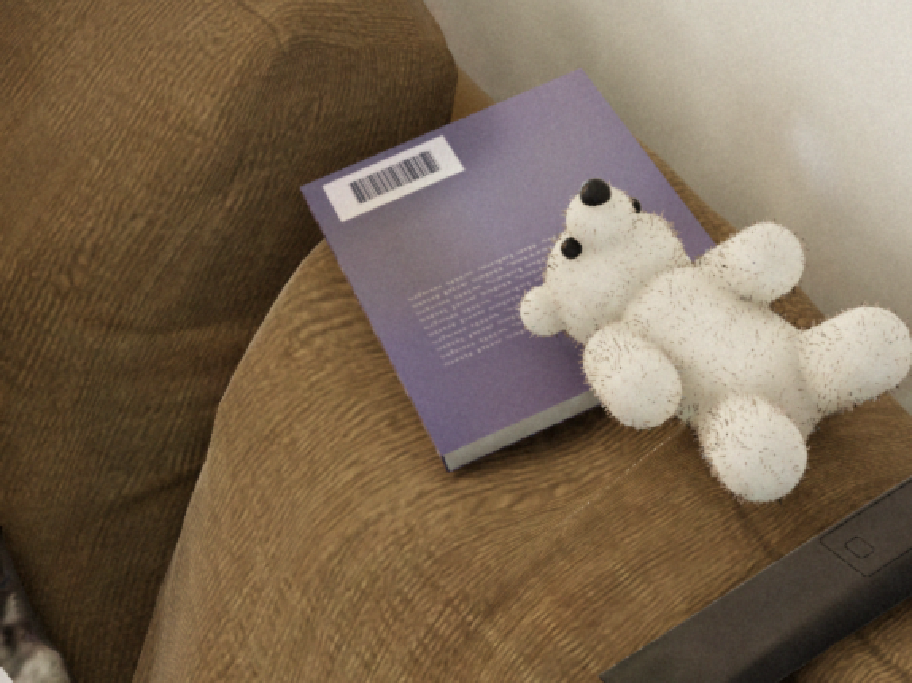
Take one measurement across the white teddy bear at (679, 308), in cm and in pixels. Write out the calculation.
Actual span ~ 14.1 cm
Endpoints: (564, 231), (837, 413)
Span in pixels = sqrt((837 - 564)**2 + (413 - 231)**2) = 328 px
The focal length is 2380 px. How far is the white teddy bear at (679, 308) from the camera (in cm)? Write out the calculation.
Depth = focal length * actual span / span in pixels = 2380 * 14.1 / 328 = 102.3 cm
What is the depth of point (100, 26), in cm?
133.1
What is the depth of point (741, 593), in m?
0.914
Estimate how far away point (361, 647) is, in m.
1.024
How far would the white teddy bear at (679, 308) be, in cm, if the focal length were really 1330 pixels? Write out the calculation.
Depth = focal length * actual span / span in pixels = 1330 * 14.1 / 328 = 57.2 cm
